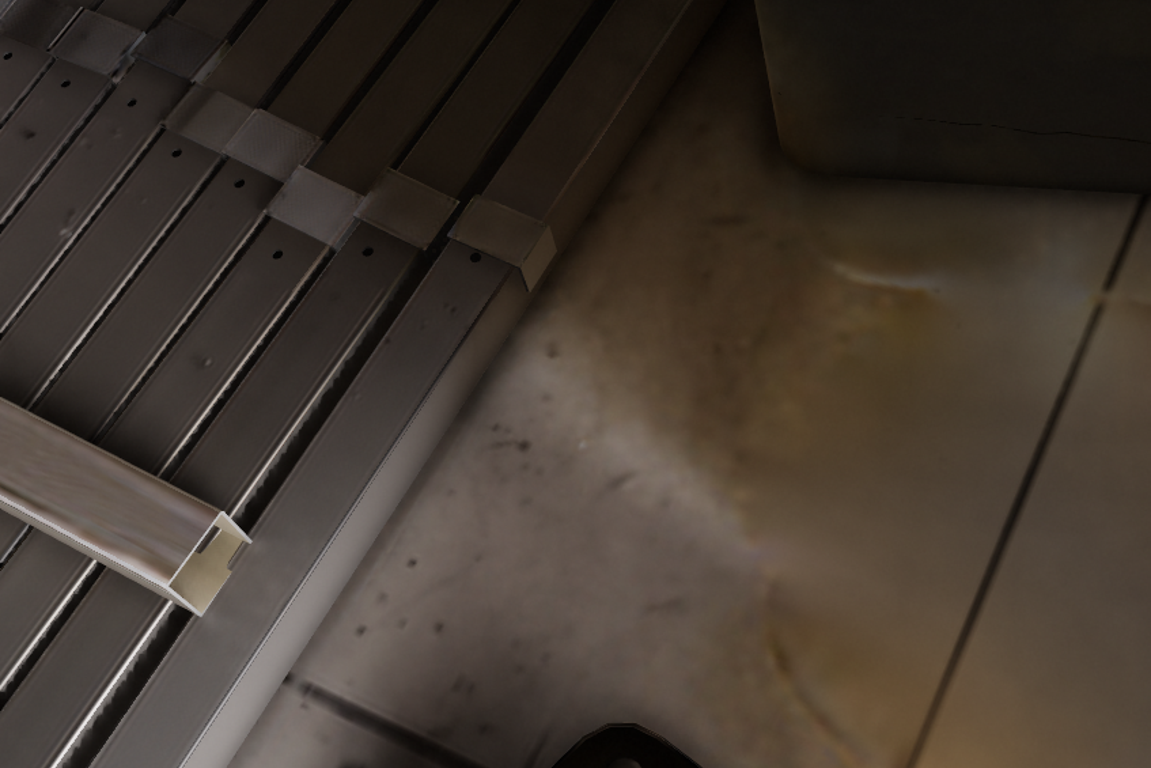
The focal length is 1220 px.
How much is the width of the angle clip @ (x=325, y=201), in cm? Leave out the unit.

2.6

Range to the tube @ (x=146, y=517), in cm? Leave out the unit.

31.4

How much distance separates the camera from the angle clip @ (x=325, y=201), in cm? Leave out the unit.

37.0

